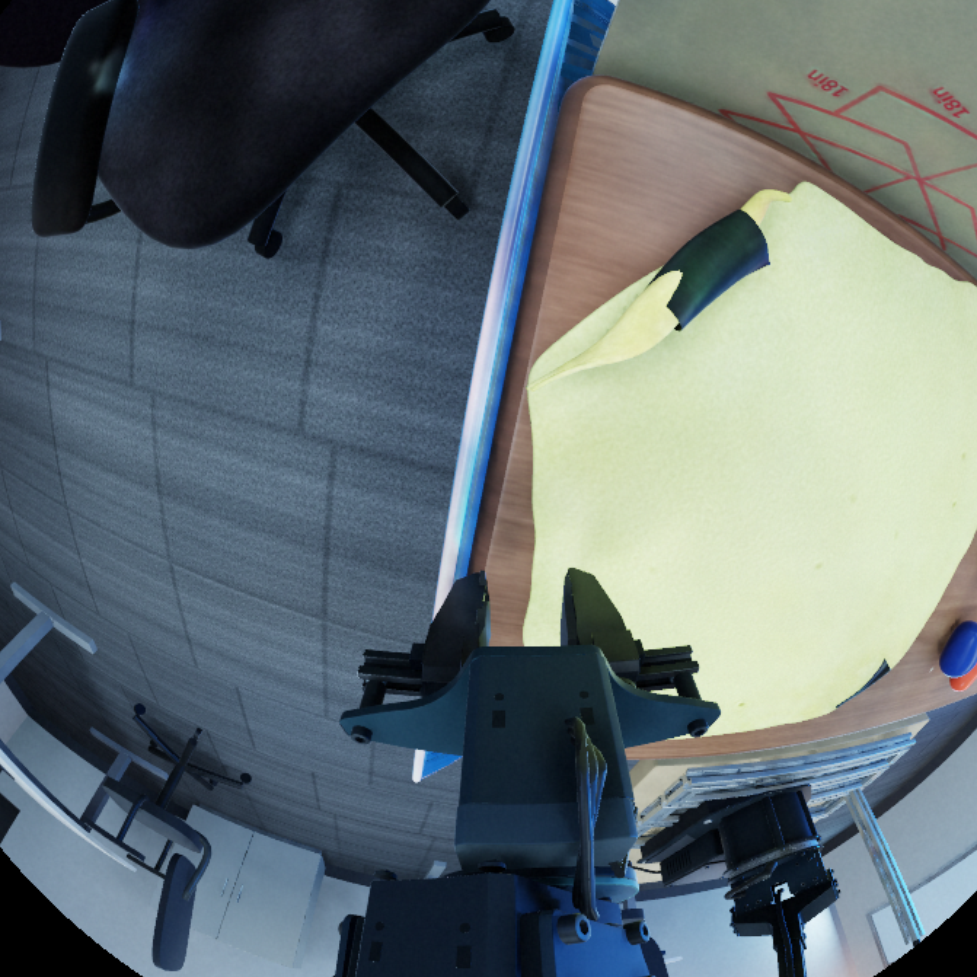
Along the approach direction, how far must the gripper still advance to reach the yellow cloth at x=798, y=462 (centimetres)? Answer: 2.0 centimetres.
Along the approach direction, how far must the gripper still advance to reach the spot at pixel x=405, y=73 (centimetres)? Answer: 27.1 centimetres.
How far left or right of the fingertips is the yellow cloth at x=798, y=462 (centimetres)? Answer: 11.6 centimetres to the right.
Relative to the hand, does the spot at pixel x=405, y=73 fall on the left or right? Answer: Left.
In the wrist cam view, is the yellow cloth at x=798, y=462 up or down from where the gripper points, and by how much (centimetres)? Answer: 4.1 centimetres up.
